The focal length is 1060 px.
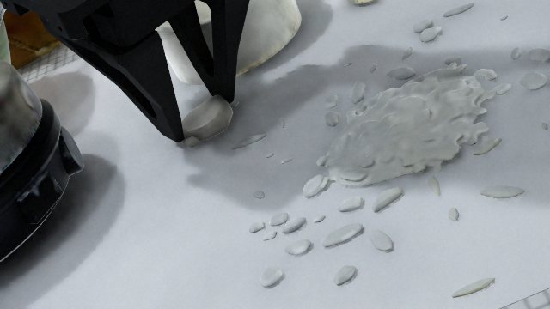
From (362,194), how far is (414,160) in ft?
0.077

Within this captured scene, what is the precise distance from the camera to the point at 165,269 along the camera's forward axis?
41.7 centimetres

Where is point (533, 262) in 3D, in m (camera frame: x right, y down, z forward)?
(0.080, 0.033, 0.329)

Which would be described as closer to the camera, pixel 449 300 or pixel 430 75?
pixel 449 300

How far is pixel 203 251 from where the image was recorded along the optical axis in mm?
415

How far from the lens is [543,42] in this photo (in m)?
0.438

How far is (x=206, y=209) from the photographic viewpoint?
1.450 feet

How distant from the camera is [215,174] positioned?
0.464m

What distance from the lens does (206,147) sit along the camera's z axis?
1.605 feet

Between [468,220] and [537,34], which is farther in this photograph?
[537,34]

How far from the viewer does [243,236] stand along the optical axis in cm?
41.2

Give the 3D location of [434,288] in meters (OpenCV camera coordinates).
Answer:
(0.051, 0.043, 0.338)

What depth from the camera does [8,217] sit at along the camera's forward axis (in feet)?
1.490

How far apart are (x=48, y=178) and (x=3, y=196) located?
24mm

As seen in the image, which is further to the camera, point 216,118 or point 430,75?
point 216,118

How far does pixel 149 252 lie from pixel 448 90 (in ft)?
0.452

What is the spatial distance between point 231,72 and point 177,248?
0.335 ft
